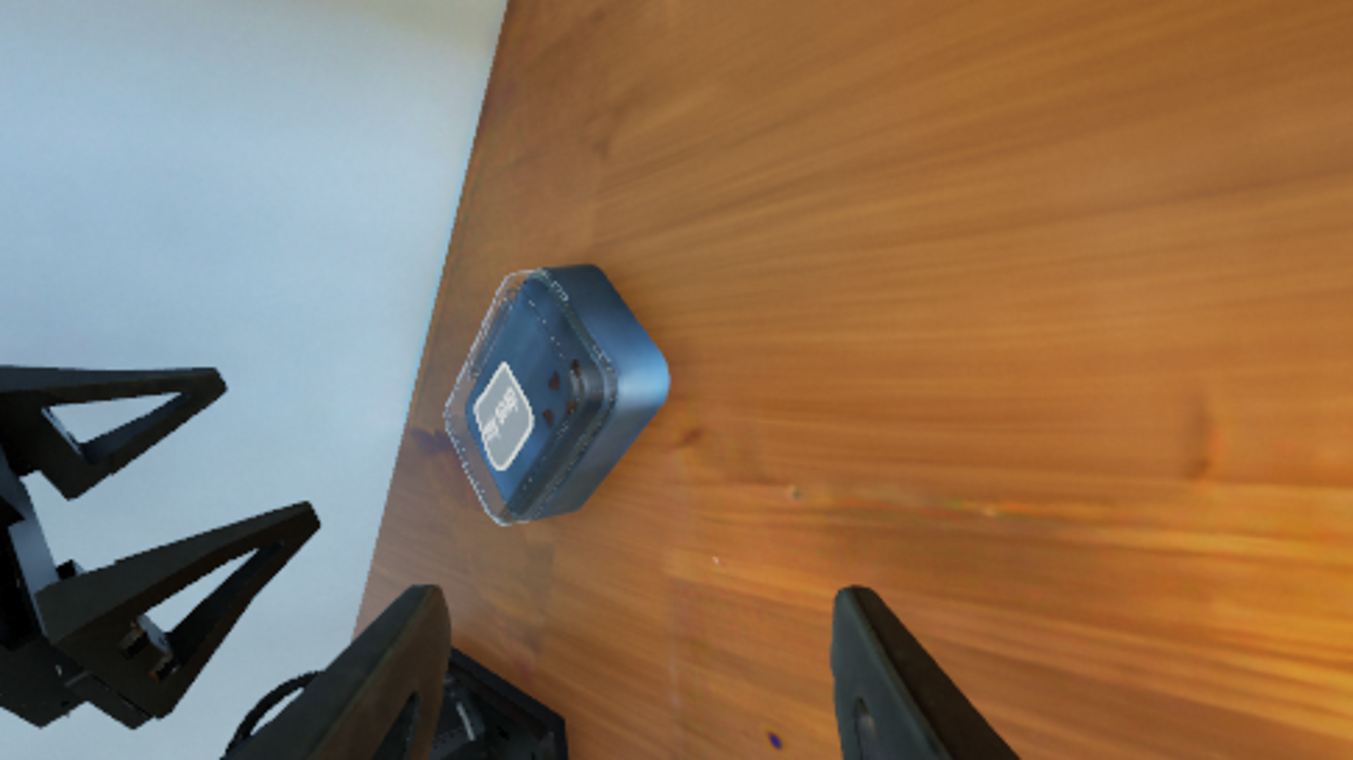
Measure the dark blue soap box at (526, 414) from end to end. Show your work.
Real span: about 12.6 cm
Opposite edges: (473, 483), (620, 295)
Span in pixels = sqrt((620 - 473)^2 + (483 - 295)^2) = 239 px
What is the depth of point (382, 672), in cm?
7.6
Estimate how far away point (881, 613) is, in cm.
8.8
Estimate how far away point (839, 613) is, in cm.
9.6
